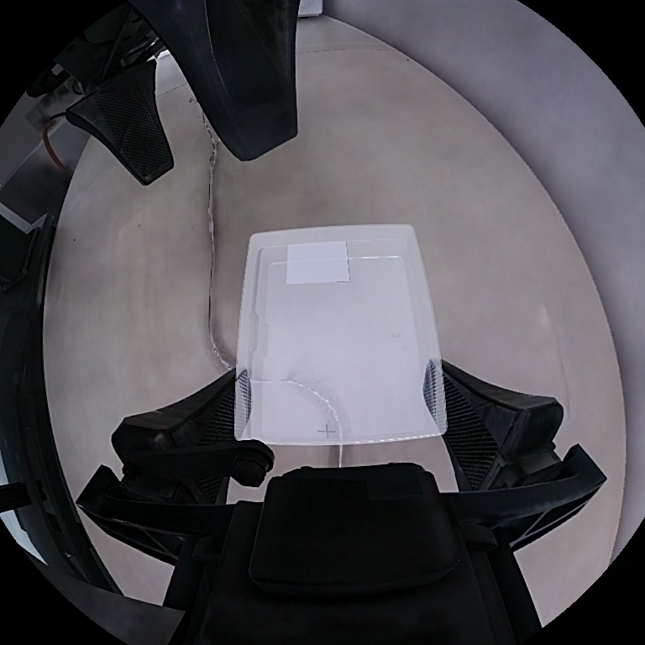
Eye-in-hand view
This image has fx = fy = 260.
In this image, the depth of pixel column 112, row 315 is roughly 19.5 centimeters.
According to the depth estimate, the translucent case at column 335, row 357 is 10.8 centimeters from the camera.
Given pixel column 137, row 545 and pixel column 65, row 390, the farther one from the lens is pixel column 65, row 390.
